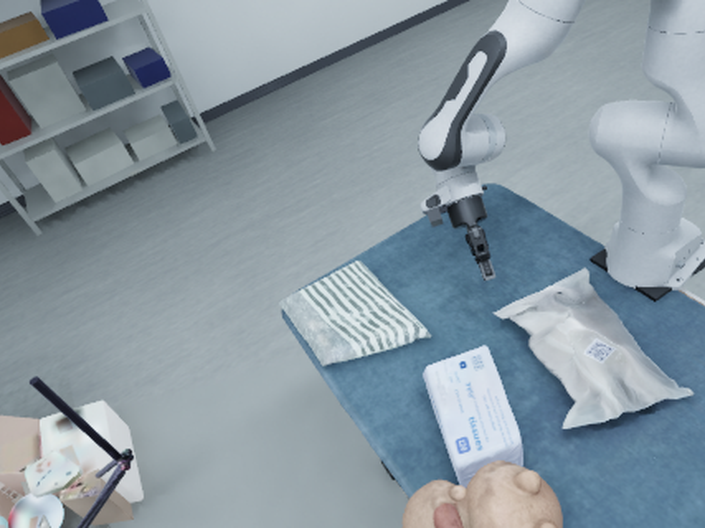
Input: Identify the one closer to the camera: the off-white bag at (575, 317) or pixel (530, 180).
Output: The off-white bag at (575, 317).
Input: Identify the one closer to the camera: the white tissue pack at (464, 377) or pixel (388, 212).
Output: The white tissue pack at (464, 377).
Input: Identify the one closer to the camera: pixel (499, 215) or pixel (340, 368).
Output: Pixel (340, 368).
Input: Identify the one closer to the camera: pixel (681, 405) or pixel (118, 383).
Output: Pixel (681, 405).
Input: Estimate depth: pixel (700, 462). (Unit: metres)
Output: 0.865 m.
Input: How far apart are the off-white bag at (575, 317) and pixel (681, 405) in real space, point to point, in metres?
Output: 0.231 m.
